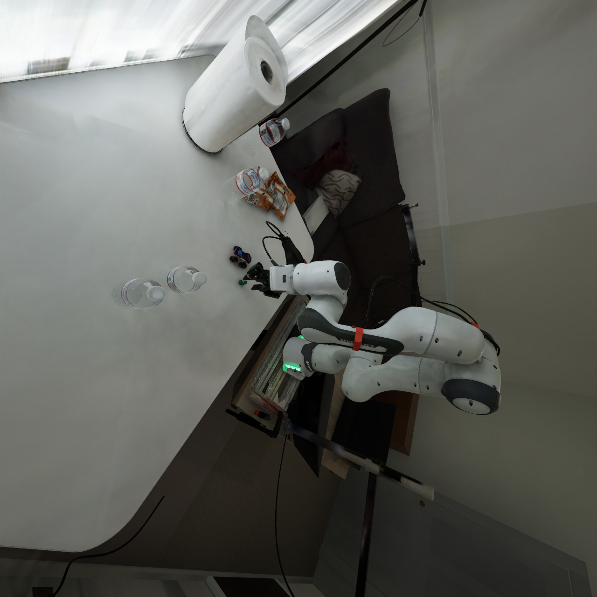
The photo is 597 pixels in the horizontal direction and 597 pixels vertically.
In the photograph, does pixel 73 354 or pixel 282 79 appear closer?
pixel 73 354

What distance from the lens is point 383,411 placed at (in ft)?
4.59

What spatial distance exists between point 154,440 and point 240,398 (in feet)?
1.01

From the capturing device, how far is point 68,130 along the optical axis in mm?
458

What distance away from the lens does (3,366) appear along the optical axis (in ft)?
1.30

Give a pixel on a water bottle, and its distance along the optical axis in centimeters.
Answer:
[261, 135], 72.3 centimeters

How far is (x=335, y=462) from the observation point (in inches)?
55.12

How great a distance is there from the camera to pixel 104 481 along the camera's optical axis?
1.668 feet

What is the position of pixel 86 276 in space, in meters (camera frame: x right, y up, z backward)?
(-0.458, 0.047, -0.481)

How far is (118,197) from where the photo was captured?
1.716 feet

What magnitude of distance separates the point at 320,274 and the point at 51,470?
0.68 metres

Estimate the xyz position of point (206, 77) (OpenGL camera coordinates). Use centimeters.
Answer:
(-22.9, 55.0, -55.4)

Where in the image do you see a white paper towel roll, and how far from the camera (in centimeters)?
[223, 92], 51.4 centimeters

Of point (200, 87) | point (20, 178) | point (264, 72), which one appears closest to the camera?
point (20, 178)

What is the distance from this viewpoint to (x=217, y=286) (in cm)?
72.5

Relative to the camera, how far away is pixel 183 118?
24.62 inches

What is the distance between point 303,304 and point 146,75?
903 millimetres

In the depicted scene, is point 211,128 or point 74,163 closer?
point 74,163

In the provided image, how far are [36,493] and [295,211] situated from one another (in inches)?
43.45
